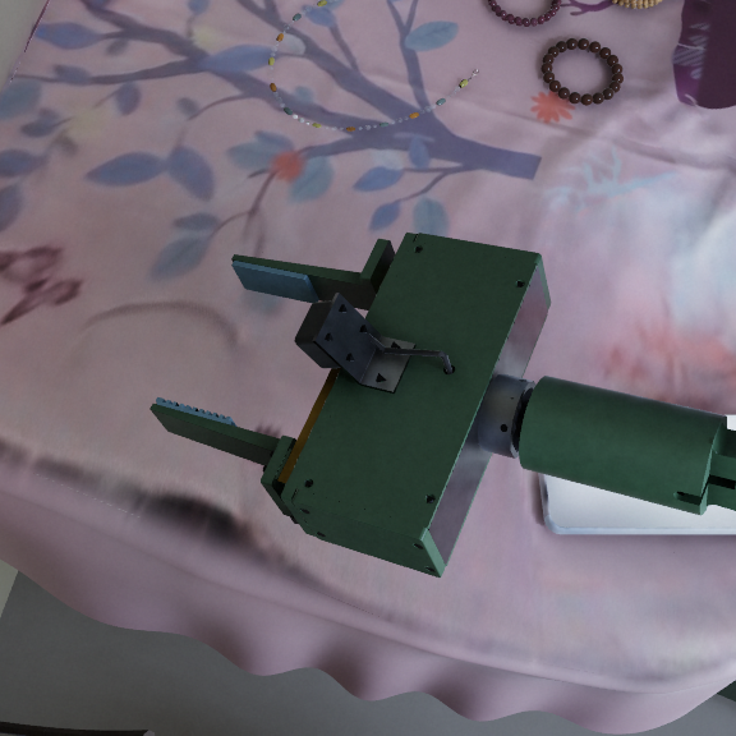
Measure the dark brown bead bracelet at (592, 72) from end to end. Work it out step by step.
Actual span ≈ 6.1 cm
Edge pixels: (542, 72), (621, 72)
Span in pixels = 621 - 542 = 79 px
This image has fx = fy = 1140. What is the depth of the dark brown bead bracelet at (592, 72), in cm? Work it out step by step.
Depth = focal length · actual span / span in pixels = 1140 · 6.1 / 79 = 88.0 cm
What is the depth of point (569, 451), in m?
0.489
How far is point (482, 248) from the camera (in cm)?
55.2
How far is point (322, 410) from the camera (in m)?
0.530
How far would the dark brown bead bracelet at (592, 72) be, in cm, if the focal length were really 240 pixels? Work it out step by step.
Depth = focal length · actual span / span in pixels = 240 · 6.1 / 79 = 18.5 cm
